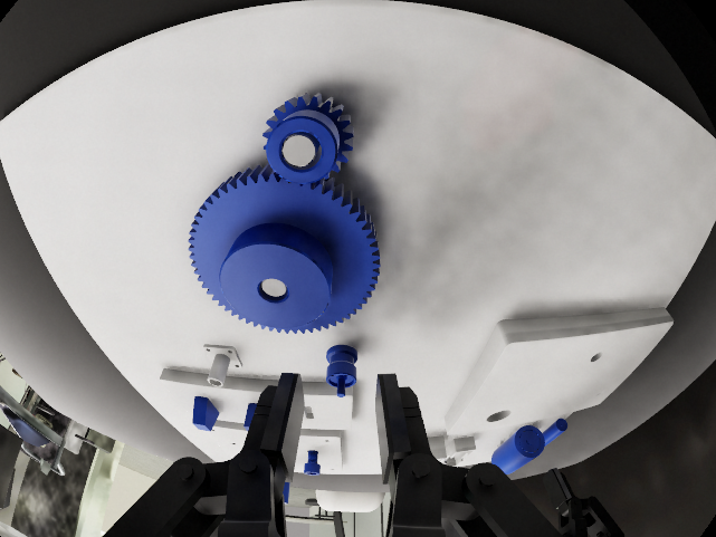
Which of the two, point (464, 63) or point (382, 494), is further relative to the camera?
point (382, 494)

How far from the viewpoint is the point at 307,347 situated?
0.132 metres

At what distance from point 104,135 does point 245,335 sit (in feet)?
0.334

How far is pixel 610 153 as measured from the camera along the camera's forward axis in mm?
74

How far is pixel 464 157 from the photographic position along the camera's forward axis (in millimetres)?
80

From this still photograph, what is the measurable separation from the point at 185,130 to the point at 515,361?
158 millimetres

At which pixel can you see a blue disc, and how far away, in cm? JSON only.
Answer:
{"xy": [333, 278], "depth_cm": 9.4}

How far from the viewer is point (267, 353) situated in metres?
0.135

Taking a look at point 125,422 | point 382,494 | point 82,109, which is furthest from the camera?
point 382,494

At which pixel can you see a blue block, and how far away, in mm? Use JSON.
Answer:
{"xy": [203, 414], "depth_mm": 145}

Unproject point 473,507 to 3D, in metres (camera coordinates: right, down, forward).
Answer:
(0.033, 0.066, 0.060)

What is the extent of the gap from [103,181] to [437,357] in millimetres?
164

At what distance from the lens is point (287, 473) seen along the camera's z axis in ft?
0.259

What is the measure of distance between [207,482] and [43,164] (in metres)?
0.134

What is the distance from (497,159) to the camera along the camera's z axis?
0.080 meters

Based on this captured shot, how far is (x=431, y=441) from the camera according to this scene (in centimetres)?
20.8

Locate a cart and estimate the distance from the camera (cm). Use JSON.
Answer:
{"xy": [54, 435], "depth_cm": 62.7}

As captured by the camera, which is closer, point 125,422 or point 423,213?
point 423,213

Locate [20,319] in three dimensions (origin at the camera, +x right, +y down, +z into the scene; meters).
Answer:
(-0.298, 0.041, 0.139)

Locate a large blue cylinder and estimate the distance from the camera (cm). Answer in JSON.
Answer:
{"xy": [530, 439], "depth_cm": 20.6}

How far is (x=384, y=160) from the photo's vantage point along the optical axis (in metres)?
0.081
